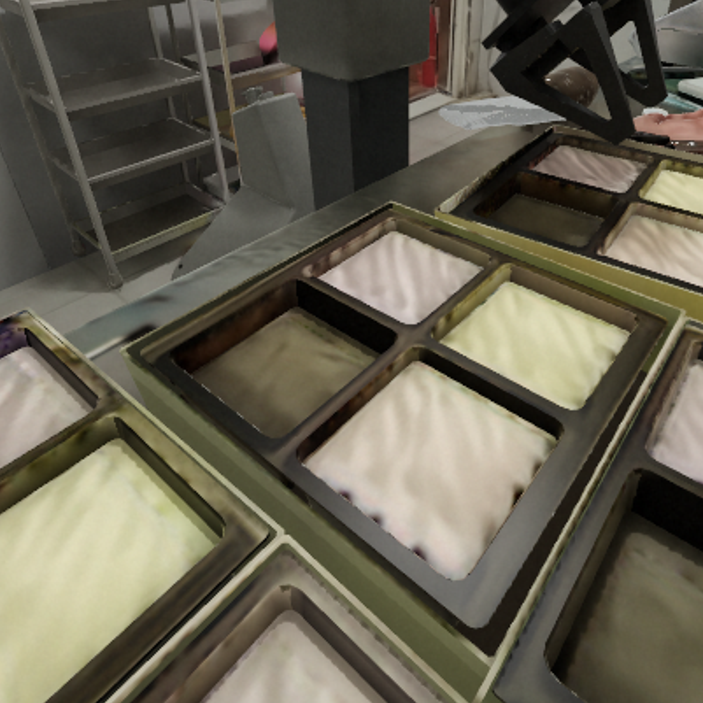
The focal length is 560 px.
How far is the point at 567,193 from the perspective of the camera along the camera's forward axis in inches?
13.62

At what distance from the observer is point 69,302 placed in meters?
1.663

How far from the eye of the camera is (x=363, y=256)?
30.5cm

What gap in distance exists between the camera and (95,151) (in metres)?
1.636

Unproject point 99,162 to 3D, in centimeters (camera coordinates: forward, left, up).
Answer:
(159.6, 70.4, 56.3)

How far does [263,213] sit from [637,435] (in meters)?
0.937

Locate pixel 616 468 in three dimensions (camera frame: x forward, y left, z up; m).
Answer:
(0.191, -0.090, -0.036)

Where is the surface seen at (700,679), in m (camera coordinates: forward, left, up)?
(0.166, -0.097, -0.086)

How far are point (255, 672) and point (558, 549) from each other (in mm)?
88

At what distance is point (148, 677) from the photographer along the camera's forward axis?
16.2cm

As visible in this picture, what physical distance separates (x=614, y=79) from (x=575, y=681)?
0.273 meters

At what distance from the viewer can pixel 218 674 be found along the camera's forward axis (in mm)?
171

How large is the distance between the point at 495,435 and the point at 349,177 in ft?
2.195

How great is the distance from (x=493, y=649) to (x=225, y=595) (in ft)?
0.280

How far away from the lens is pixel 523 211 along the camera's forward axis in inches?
13.65

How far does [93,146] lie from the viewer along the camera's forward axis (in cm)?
162.8

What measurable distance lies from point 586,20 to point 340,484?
0.832 feet

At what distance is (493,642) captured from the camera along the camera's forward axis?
0.195m
